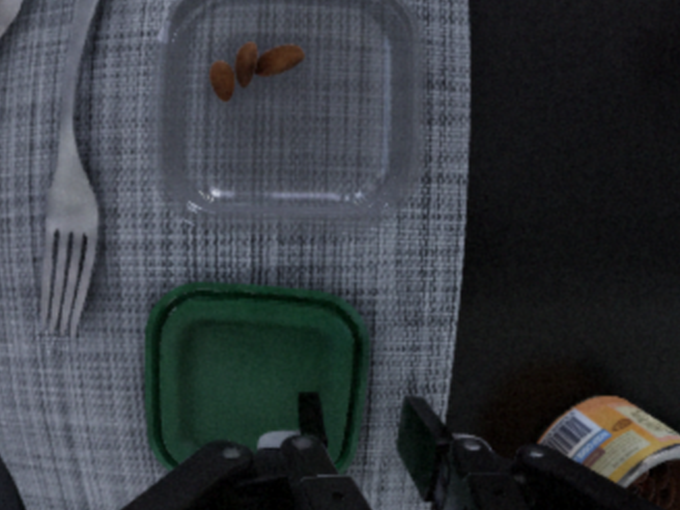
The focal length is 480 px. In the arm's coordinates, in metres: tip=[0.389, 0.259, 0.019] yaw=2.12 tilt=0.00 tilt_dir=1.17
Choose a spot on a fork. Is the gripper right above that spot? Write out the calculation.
Fork: pixel (69, 177)
Spot straight below the gripper: (348, 392)
Offset right in the picture ≈ -0.115 m
Offset up in the picture ≈ 0.080 m
Picture right, in the arm's axes = (cos(yaw), sin(yaw)) = (cos(2.12), sin(2.12)) = (-0.522, 0.853)
Picture up, in the arm's axes = (-sin(yaw), cos(yaw)) = (-0.853, -0.522)
Move = offset right × picture right + offset up × picture up = -0.115 × (-0.522, 0.853) + 0.080 × (-0.853, -0.522) = (-0.008, -0.140) m
Target = tip + move = (0.389, 0.259) + (-0.008, -0.140) = (0.381, 0.119) m
Distance to move = √((-0.008)² + (-0.140)²) = 0.140 m
Lined up (within 0.02 m)? 0.140 ≥ 0.02, so no
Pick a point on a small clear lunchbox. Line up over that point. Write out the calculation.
Small clear lunchbox: pixel (353, 166)
Spot straight below the gripper: (348, 392)
Offset right in the picture ≈ -0.005 m
Offset up in the picture ≈ 0.089 m
Picture right, in the arm's axes = (cos(yaw), sin(yaw)) = (cos(2.12), sin(2.12)) = (-0.522, 0.853)
Picture up, in the arm's axes = (-sin(yaw), cos(yaw)) = (-0.853, -0.522)
Move = offset right × picture right + offset up × picture up = -0.005 × (-0.522, 0.853) + 0.089 × (-0.853, -0.522) = (-0.073, -0.051) m
Target = tip + move = (0.389, 0.259) + (-0.073, -0.051) = (0.316, 0.208) m
Distance to move = √((-0.073)² + (-0.051)²) = 0.089 m
Lined up already (within 0.02 m)? 0.089 ≥ 0.02, so no
